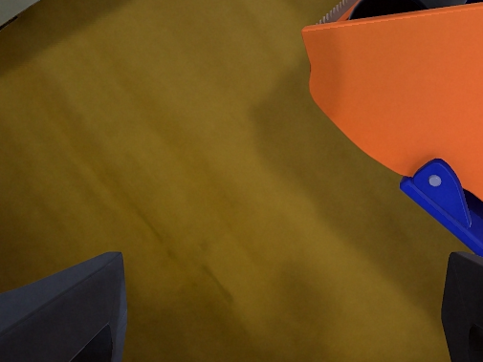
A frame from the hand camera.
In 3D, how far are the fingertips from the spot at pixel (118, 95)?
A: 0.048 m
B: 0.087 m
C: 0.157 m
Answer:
C
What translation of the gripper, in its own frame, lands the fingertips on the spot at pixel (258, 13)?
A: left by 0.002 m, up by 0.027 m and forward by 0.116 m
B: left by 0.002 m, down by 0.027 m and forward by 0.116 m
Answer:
A
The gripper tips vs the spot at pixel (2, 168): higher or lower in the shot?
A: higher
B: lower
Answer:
B
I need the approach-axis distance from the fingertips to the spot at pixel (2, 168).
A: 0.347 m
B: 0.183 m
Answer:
B
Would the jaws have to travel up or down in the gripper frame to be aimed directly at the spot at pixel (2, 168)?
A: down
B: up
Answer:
A
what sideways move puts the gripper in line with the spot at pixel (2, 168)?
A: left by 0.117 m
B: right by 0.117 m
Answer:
A
